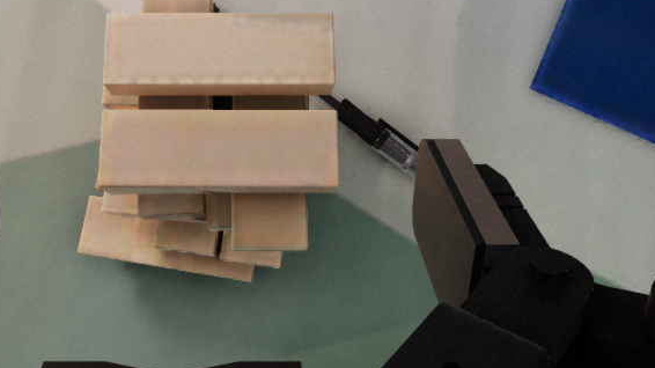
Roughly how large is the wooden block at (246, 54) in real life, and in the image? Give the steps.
Physical span ≈ 7.5 cm
Edges: (104, 54), (334, 54)
Span in pixels = 334 - 104 = 230 px
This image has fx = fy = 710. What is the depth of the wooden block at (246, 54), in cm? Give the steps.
Depth = focal length × physical span / span in pixels = 710 × 7.5 / 230 = 23.2 cm
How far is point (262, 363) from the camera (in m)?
0.085
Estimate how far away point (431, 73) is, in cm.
35.4
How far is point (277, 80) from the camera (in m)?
0.228
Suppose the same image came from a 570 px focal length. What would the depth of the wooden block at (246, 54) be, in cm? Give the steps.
Depth = focal length × physical span / span in pixels = 570 × 7.5 / 230 = 18.6 cm
